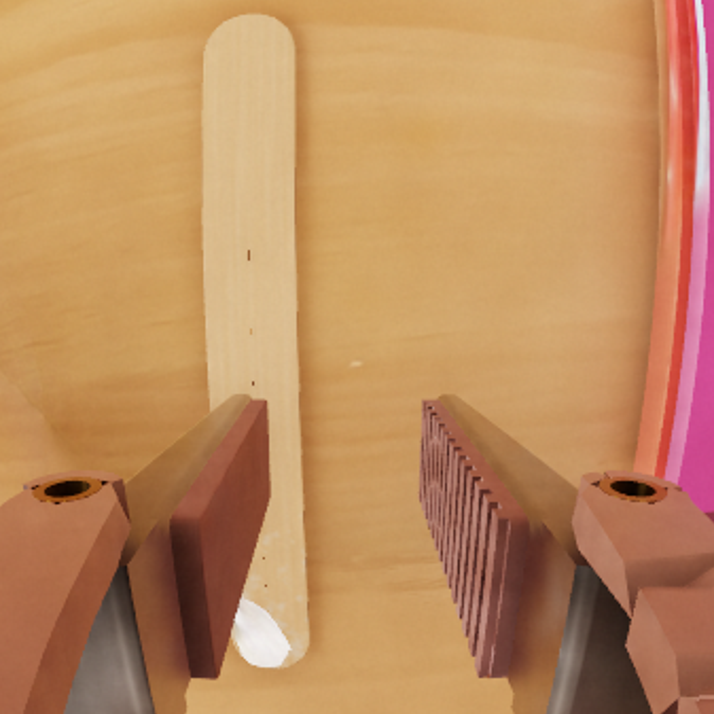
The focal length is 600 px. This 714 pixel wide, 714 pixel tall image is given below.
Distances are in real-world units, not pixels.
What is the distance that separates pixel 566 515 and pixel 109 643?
0.042 metres

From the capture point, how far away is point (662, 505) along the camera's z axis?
0.041m

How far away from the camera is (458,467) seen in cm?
7.4

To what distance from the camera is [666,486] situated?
0.045 metres

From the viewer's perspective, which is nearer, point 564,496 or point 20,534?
point 20,534

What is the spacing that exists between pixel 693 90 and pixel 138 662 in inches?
7.36

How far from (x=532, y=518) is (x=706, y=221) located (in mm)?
132

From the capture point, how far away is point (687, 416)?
15.1 centimetres

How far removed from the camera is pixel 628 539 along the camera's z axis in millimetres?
35

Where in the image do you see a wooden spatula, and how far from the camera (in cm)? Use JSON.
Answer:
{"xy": [251, 242], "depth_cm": 16.1}

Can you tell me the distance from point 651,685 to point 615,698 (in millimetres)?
23

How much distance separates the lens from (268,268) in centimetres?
16.2

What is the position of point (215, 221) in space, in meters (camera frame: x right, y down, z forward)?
(-0.039, -0.038, 0.160)

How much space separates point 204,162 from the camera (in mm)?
158

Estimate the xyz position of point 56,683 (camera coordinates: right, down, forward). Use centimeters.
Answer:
(-1.5, 1.5, 2.3)

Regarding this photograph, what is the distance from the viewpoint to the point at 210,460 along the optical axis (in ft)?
0.233
